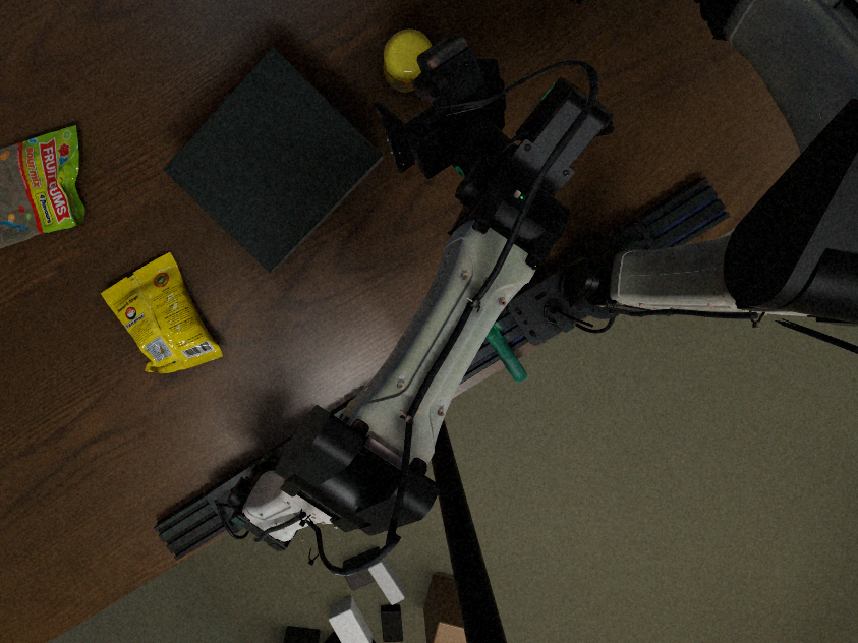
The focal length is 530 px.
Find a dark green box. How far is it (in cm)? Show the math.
Pixel: (256, 167)
Opposite edges: (214, 220), (329, 101)
Apparent span = sqrt((329 - 214)**2 + (220 - 101)**2) = 165 px
Actual span ~ 20.1 cm
Distance from the camera = focal length * actual span / apparent span = 530 * 20.1 / 165 = 64.6 cm
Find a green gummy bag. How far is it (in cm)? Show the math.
Pixel: (35, 186)
Opposite edges: (11, 145), (35, 235)
Apparent span = sqrt((35 - 11)**2 + (235 - 145)**2) = 93 px
Actual span ~ 12.9 cm
Distance from the camera = focal length * actual span / apparent span = 530 * 12.9 / 93 = 73.5 cm
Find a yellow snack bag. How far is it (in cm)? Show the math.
Pixel: (149, 294)
Opposite edges: (135, 271), (185, 369)
Apparent span = sqrt((185 - 135)**2 + (369 - 271)**2) = 110 px
Actual span ~ 15.4 cm
Distance from the camera = focal length * actual span / apparent span = 530 * 15.4 / 110 = 74.2 cm
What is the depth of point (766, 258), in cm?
31.4
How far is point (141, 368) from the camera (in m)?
0.777
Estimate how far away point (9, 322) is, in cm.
78.1
